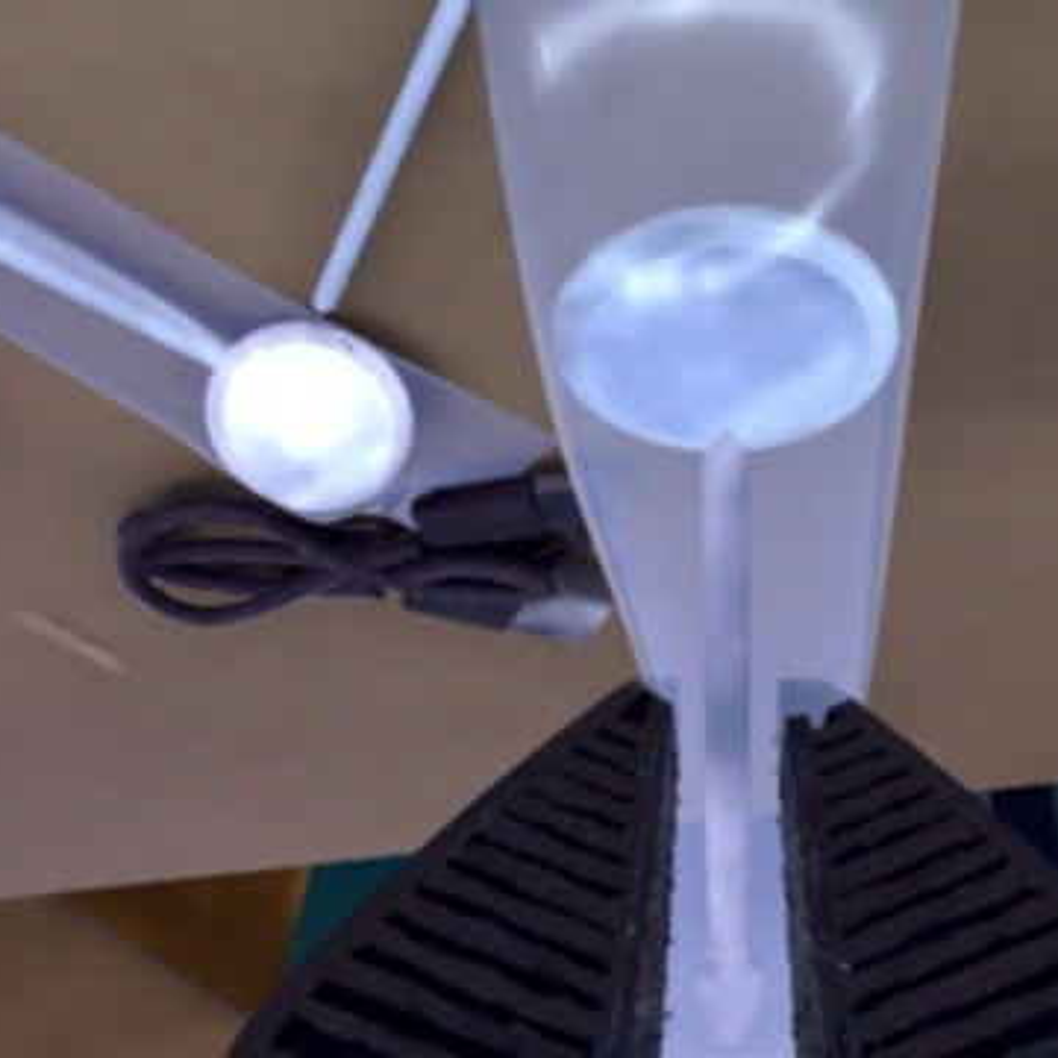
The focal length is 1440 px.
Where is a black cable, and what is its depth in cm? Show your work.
Pixel: (465, 521)
Endpoints: (117, 559), (578, 559)
Span in the image = 578 − 117 = 461 px
Physical span ≈ 5.7 cm
Distance from the camera = focal length × physical span ÷ span in the image = 1440 × 5.7 ÷ 461 = 17.8 cm
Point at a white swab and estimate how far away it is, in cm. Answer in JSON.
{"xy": [395, 145], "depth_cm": 13.4}
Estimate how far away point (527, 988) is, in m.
0.10
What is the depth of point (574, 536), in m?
0.18
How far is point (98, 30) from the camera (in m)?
0.13
